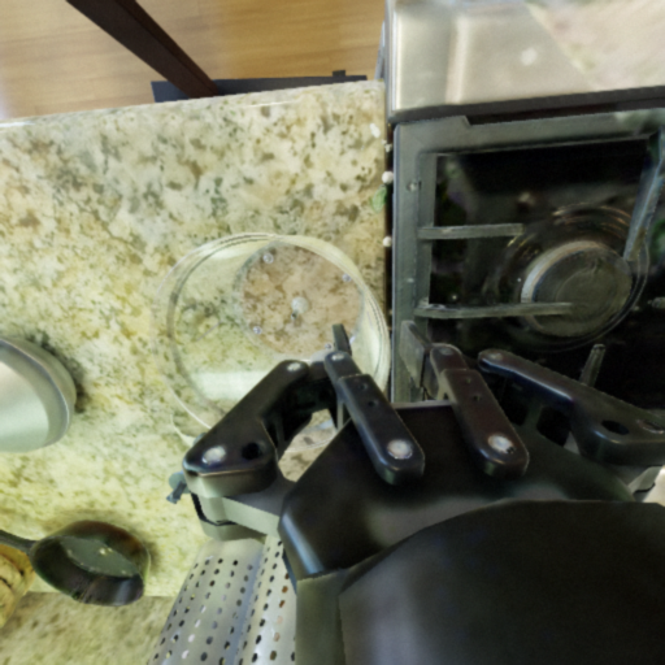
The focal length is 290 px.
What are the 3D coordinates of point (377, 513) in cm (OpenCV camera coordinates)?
(1.0, 3.9, 6.2)

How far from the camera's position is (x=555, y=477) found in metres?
0.069

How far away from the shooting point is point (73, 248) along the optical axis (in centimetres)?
25.3

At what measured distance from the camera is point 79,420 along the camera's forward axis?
331mm

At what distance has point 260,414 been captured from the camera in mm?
89

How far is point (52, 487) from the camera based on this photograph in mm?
380

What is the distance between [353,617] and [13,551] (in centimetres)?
68.0

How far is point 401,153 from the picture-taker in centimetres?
19.0

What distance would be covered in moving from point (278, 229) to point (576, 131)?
0.678 feet

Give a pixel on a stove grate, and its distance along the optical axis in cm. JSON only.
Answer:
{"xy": [431, 143], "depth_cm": 18.6}

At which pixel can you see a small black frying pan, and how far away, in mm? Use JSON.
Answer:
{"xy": [124, 563], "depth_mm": 429}

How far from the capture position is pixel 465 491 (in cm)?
6.6

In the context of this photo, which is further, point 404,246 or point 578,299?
point 578,299

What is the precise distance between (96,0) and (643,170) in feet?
2.831

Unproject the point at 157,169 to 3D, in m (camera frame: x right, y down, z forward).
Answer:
(-0.136, -0.126, 0.224)

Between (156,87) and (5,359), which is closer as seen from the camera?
(5,359)

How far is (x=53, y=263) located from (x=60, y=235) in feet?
0.092

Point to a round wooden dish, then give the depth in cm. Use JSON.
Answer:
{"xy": [17, 583], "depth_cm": 42.3}

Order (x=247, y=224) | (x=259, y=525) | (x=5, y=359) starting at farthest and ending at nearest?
(x=5, y=359)
(x=247, y=224)
(x=259, y=525)

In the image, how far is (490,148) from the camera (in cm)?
18.7
